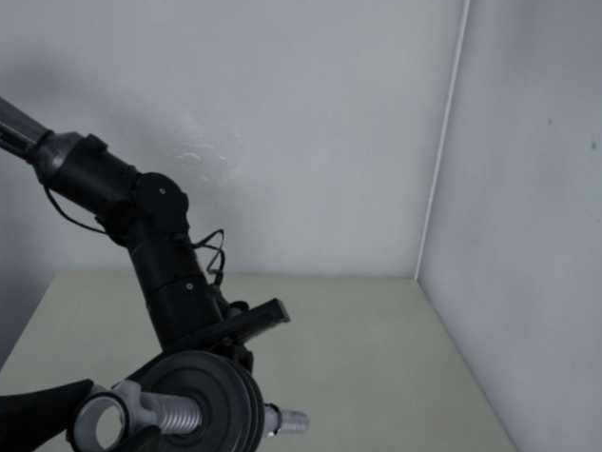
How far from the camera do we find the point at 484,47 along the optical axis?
866mm

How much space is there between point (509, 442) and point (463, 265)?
284mm

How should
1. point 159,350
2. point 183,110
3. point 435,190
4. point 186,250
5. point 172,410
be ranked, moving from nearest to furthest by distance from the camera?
point 172,410 < point 186,250 < point 159,350 < point 183,110 < point 435,190

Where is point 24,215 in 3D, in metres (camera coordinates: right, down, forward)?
(-0.503, -0.019, 1.023)

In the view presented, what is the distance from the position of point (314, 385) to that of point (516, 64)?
0.541 m

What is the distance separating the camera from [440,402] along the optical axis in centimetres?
81.2

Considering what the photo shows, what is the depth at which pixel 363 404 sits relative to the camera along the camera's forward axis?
79.5 centimetres

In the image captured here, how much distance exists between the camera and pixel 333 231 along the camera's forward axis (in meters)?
1.086

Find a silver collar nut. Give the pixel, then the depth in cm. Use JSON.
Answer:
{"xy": [83, 416], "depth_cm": 31.8}

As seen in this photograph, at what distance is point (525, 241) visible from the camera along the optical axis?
0.734 m

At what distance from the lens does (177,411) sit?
36.9 centimetres

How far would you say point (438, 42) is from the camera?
950 mm

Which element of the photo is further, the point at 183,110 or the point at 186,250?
the point at 183,110

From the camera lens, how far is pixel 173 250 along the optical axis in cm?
50.1

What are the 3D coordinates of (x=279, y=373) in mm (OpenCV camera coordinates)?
(-33, 222, 843)

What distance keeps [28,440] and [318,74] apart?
2.541 feet

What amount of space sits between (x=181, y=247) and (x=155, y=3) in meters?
0.551

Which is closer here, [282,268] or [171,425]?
[171,425]
